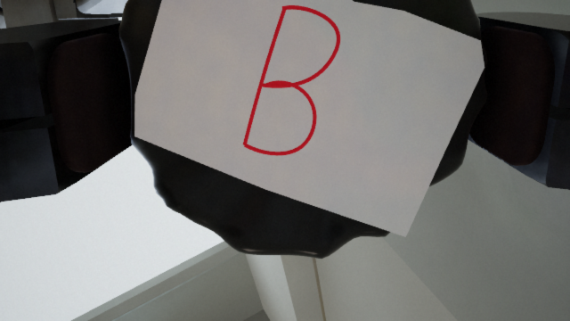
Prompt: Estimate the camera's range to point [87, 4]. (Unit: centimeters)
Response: 26.5 centimeters

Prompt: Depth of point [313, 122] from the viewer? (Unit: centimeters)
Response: 12.3 centimeters

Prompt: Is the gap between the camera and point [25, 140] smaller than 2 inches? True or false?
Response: false

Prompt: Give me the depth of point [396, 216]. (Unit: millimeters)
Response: 129 millimeters

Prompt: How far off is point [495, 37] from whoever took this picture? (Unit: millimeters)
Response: 123 millimeters

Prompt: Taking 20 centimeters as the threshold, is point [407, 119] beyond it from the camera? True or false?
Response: false

